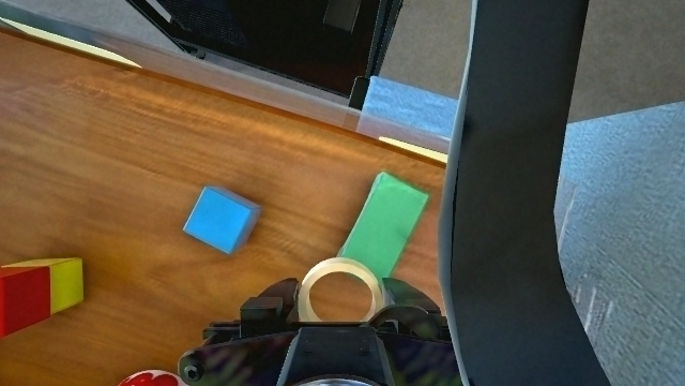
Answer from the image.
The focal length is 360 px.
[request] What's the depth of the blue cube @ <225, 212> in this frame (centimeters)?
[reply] Close to 20.2 centimeters.
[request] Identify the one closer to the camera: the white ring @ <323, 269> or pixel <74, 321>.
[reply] The white ring @ <323, 269> is closer.
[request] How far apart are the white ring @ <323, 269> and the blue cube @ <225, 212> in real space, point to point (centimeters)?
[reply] I'd say 7.1 centimeters.
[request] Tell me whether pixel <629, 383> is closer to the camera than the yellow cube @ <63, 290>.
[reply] No.
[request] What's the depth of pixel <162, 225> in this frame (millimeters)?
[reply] Approximately 231 millimeters.
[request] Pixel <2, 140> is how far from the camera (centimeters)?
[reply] The camera is 23.1 centimeters from pixel <2, 140>.
